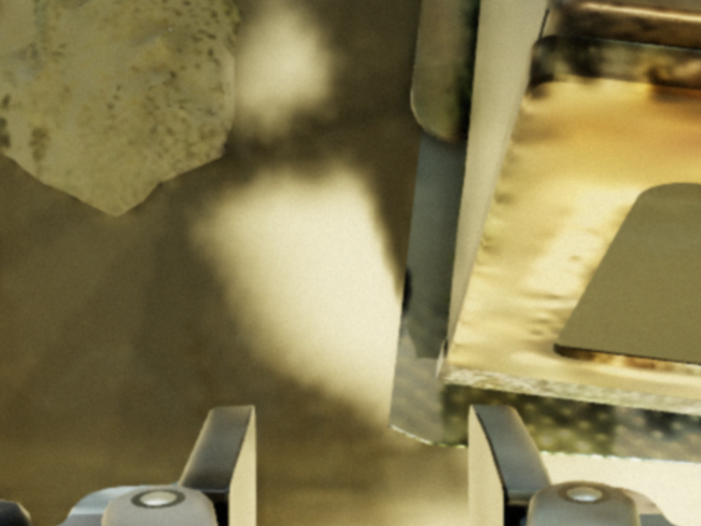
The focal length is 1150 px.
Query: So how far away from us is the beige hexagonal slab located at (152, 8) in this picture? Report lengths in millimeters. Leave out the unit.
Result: 476
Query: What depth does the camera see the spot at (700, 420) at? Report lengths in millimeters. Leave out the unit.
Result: 423
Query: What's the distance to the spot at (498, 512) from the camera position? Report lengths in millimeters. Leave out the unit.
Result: 143
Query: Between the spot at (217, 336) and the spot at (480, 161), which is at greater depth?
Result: spot at (217, 336)
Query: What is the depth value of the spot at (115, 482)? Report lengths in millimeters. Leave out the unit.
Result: 416
